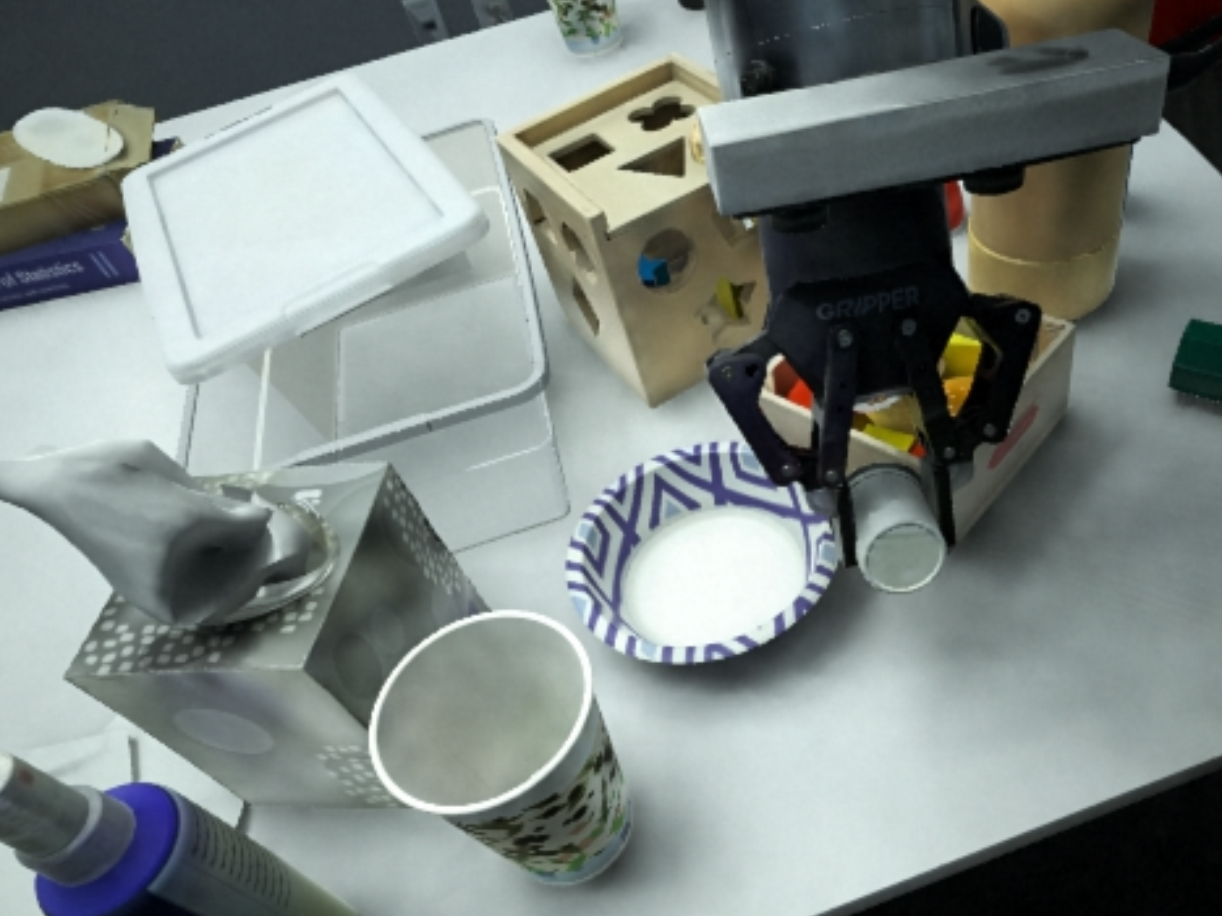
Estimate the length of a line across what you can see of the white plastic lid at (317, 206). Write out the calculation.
Physical size ~ 20.2 cm
Opposite edges: (143, 287), (434, 152)
Apparent size = sqrt((434 - 143)**2 + (287 - 152)**2) = 321 px
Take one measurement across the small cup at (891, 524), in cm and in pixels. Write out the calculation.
Physical size ~ 6.2 cm
Opposite edges: (871, 463), (914, 590)
Apparent size = sqrt((914 - 871)**2 + (590 - 463)**2) = 134 px
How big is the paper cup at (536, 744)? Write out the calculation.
Physical size ~ 11.8 cm
Opposite edges: (398, 664), (630, 799)
Apparent size = sqrt((630 - 398)**2 + (799 - 664)**2) = 268 px
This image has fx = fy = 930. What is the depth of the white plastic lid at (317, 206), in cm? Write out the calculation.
Distance = focal length * physical size / apparent size = 930 * 20.2 / 321 = 58.5 cm
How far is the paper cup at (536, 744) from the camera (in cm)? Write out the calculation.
Distance = focal length * physical size / apparent size = 930 * 11.8 / 268 = 40.9 cm
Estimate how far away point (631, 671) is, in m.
0.49
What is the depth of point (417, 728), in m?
0.38
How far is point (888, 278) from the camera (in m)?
0.36
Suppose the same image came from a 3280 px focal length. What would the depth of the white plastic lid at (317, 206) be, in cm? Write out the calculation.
Distance = focal length * physical size / apparent size = 3280 * 20.2 / 321 = 206.4 cm
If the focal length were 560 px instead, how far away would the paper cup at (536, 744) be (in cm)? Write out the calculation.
Distance = focal length * physical size / apparent size = 560 * 11.8 / 268 = 24.7 cm
